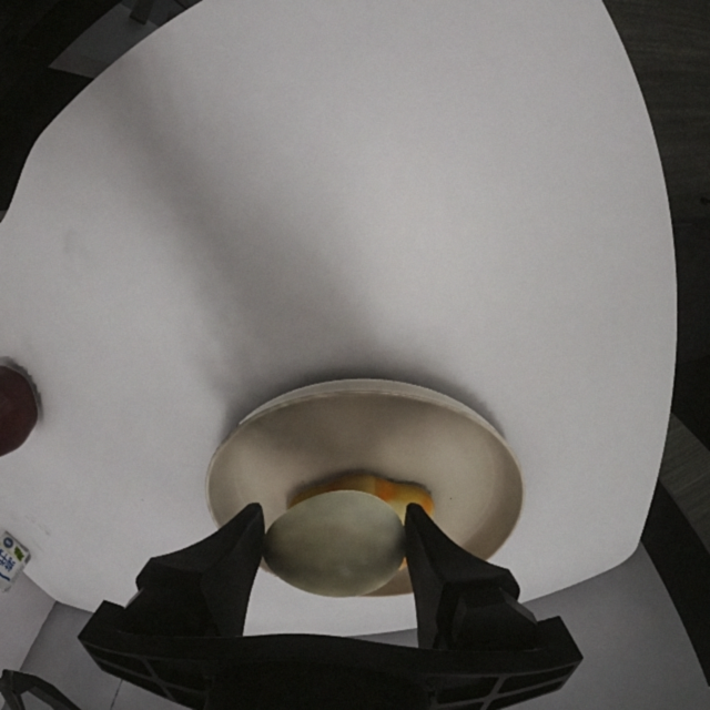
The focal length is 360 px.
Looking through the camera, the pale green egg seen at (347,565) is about 116 millimetres away.
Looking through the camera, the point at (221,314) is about 189 millimetres away.
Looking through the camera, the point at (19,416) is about 200 millimetres away.
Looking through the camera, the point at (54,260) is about 177 millimetres away.
